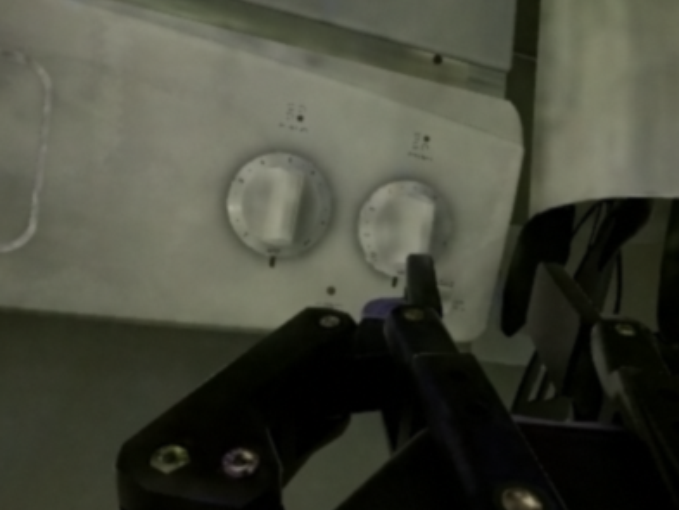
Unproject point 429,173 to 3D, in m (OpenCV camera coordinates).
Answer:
(0.052, -0.047, 0.325)

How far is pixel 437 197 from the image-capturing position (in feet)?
1.051

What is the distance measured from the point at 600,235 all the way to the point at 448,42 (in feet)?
0.503

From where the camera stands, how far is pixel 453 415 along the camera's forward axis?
0.275 ft

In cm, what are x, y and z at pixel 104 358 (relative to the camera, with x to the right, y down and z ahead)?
(-15.5, 6.9, 36.6)

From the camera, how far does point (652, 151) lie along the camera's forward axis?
0.299m

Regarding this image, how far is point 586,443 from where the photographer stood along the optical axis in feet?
0.293

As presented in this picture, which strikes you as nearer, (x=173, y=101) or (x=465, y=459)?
(x=465, y=459)

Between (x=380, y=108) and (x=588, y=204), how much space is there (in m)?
0.193

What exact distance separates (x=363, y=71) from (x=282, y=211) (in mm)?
105

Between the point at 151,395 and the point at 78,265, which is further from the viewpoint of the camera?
the point at 151,395

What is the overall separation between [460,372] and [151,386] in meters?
0.321

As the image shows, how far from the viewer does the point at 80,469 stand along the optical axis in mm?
352

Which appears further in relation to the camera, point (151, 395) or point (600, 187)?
point (151, 395)

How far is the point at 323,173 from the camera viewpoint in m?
0.309

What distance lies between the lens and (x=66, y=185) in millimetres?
278

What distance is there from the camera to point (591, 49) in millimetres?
328
